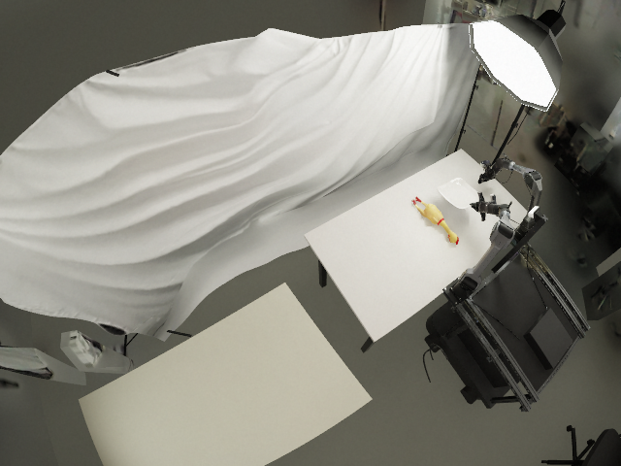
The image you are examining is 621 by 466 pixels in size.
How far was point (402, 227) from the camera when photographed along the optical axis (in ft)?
5.120

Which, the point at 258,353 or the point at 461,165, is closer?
the point at 258,353

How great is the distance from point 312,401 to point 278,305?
1.586 feet

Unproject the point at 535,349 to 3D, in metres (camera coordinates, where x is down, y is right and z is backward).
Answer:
(0.620, 1.191, -1.121)

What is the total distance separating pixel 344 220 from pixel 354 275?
33.1 centimetres

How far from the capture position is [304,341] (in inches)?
49.56

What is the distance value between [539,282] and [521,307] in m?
0.234

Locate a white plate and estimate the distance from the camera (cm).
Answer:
[458,191], 154.0 cm

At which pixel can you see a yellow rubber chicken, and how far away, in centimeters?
(432, 212), 152.8 centimeters

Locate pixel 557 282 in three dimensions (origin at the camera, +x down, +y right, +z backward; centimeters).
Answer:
(29.9, 150.9, -129.8)

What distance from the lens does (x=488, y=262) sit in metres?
1.086

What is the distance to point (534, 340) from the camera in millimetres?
1114

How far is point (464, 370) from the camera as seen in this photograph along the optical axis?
1.570m

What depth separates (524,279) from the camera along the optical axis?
53.49 inches

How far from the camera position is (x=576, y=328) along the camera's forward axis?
1.133 meters

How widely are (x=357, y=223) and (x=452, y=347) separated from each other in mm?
1055

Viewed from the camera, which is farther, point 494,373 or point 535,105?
point 494,373

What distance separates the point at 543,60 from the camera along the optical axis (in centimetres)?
75.7

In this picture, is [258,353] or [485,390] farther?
[485,390]
